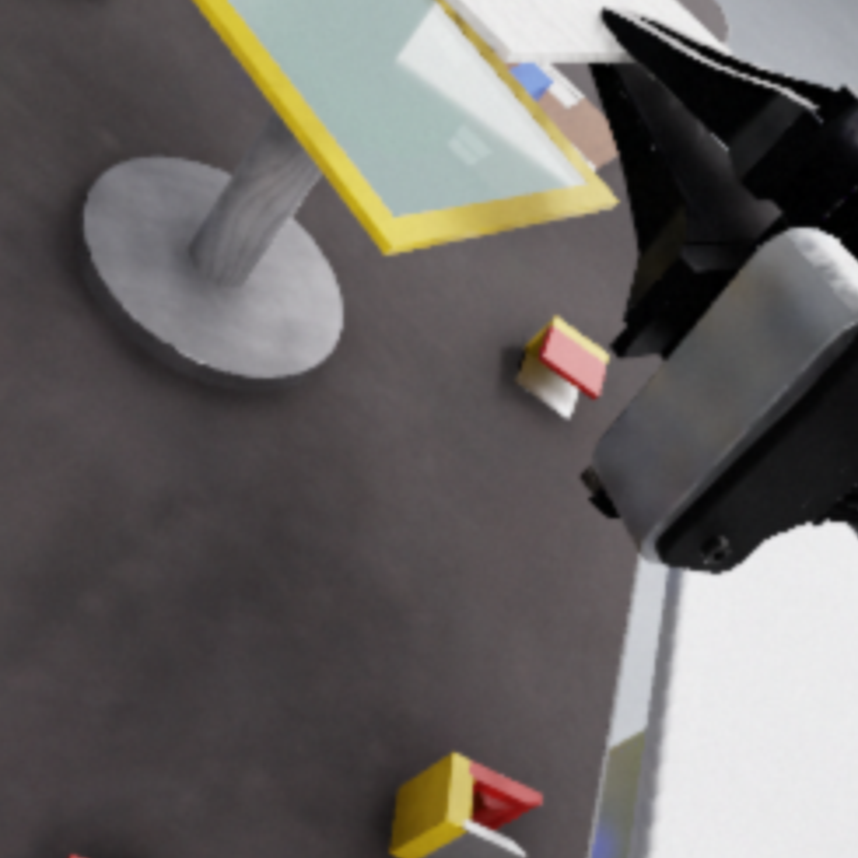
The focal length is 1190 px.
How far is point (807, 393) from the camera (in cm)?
19.5
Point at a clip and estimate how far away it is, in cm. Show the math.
Position in the image: (443, 842)
Edge pixels: (399, 793), (524, 851)
Size in the image = sqrt((524 - 399)^2 + (851 - 793)^2) = 138 px
Real size: about 3.5 cm
Depth = focal length * real size / size in the image = 1190 * 3.5 / 138 = 30.2 cm
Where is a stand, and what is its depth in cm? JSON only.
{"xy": [236, 257], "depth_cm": 38.0}
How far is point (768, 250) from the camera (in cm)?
20.5
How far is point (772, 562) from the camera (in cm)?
44.8
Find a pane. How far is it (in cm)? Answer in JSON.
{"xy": [351, 8], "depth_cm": 33.7}
